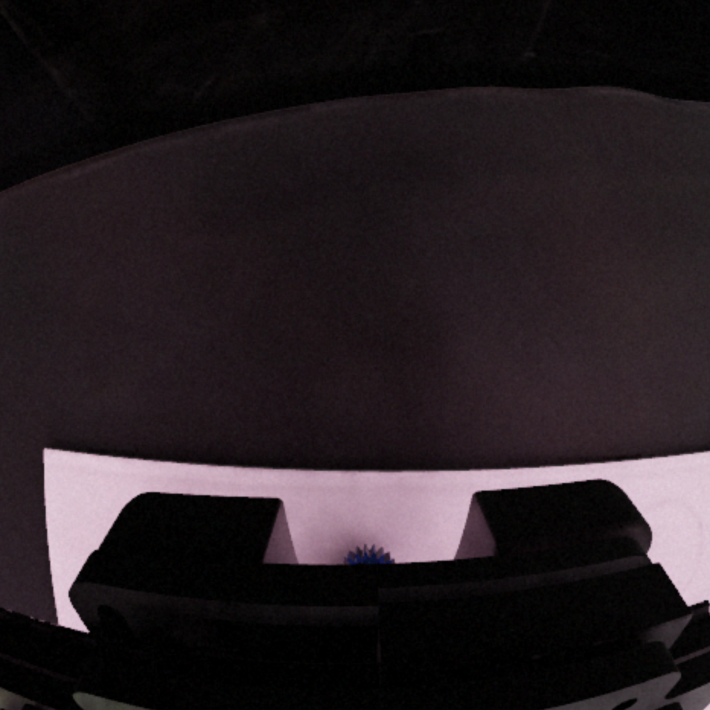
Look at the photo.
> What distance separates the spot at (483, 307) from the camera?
19.3 centimeters
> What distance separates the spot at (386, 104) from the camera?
20.2 centimeters
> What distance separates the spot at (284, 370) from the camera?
19.0 centimeters
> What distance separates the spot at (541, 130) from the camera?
20.0 centimeters
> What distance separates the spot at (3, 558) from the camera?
17.8 centimeters
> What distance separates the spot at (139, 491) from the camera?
17.8 centimeters
